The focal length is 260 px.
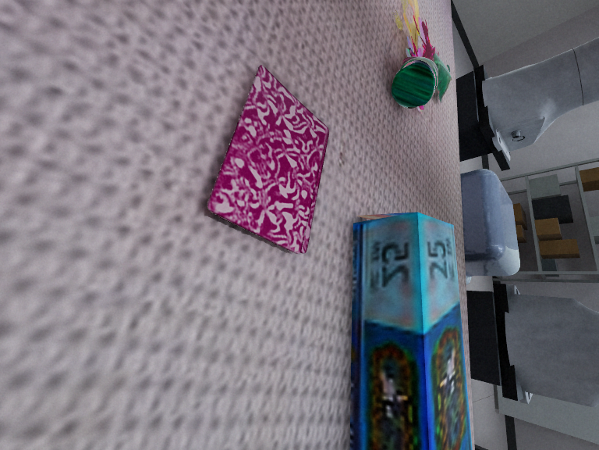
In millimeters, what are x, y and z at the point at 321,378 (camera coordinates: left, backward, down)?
(-12, -141, 85)

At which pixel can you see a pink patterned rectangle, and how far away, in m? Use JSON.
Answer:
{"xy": [285, 135], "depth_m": 0.140}

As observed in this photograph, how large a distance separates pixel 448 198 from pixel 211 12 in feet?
1.059

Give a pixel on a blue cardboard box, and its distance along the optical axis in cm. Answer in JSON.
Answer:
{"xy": [405, 394], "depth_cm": 13.2}

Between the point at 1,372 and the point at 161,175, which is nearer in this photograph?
the point at 1,372

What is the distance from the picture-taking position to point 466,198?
556 millimetres

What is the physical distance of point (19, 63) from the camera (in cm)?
7.6

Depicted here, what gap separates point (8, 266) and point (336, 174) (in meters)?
0.156

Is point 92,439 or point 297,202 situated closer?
point 92,439

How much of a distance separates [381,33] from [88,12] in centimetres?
26.1

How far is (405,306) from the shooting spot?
0.141 meters

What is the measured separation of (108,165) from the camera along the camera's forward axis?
0.088 m

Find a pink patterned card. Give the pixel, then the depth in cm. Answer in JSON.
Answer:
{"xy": [313, 202], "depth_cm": 15.1}

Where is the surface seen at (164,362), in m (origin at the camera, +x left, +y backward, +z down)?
(0.048, -0.091, 0.049)

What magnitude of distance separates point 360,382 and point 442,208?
0.793ft

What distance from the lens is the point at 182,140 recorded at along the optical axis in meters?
0.107

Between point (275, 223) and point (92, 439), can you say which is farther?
point (275, 223)

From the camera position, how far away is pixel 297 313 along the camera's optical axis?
13.6 centimetres

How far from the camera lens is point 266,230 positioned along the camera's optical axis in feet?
0.403

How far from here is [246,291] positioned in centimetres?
11.7
